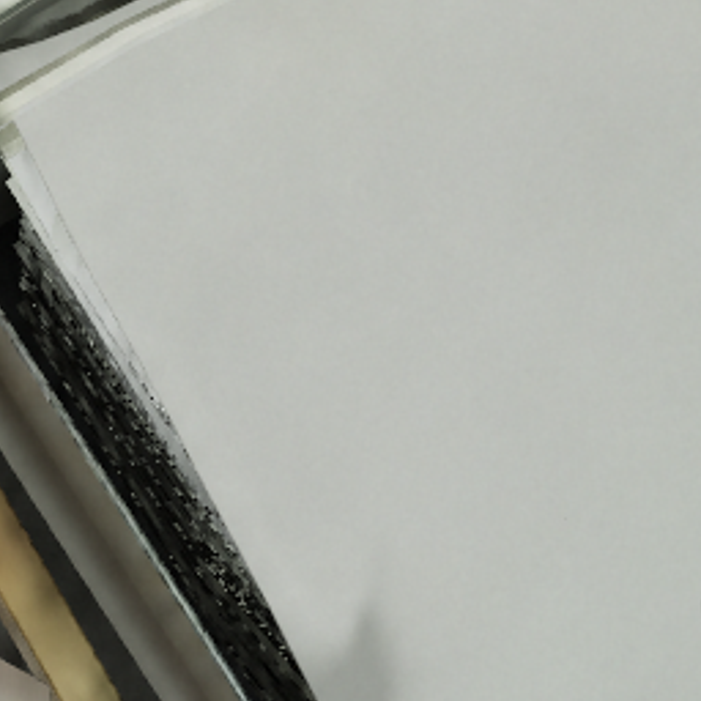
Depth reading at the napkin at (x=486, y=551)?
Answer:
17.2 inches
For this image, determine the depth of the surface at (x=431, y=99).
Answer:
17.6 inches
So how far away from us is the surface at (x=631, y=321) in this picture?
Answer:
17.5 inches
